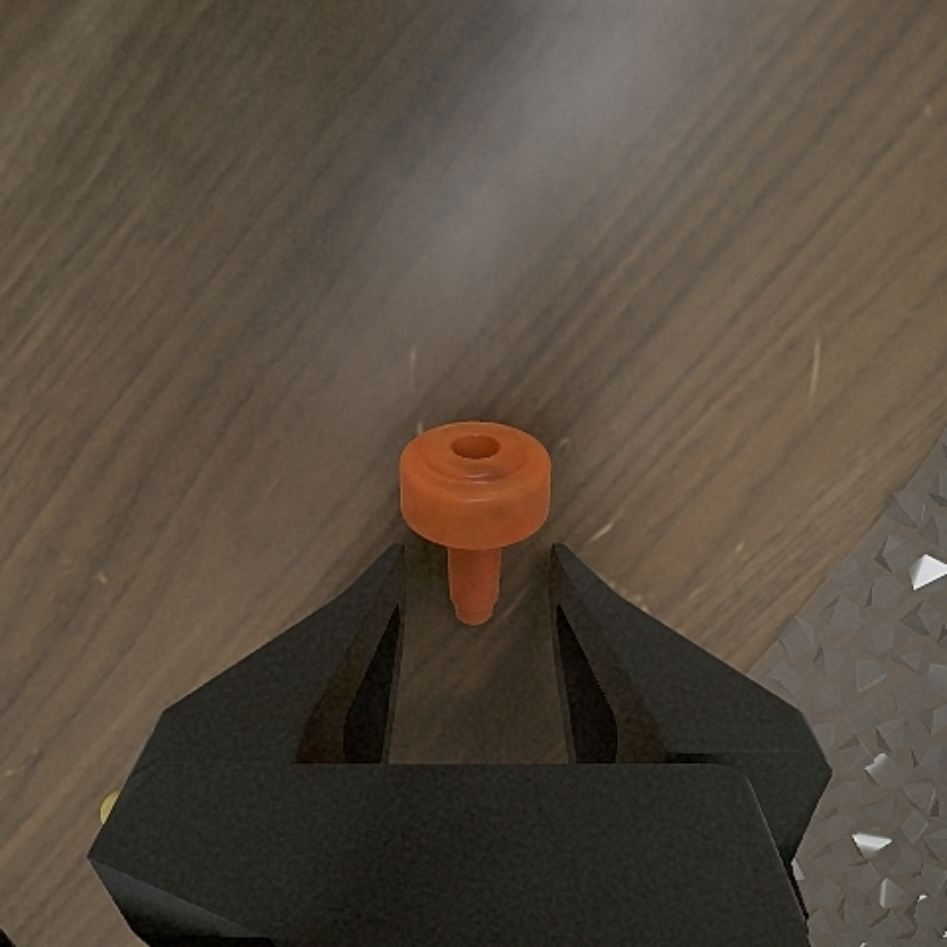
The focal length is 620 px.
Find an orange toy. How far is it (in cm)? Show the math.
Pixel: (440, 484)
Edges: (408, 523), (542, 523)
Span in the image = 542 − 408 = 134 px
Physical span ≈ 2.9 cm
Depth = focal length × physical span ÷ span in the image = 620 × 2.9 ÷ 134 = 13.4 cm
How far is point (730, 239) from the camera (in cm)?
14.3
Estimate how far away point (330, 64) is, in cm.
13.5
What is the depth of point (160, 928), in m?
0.067
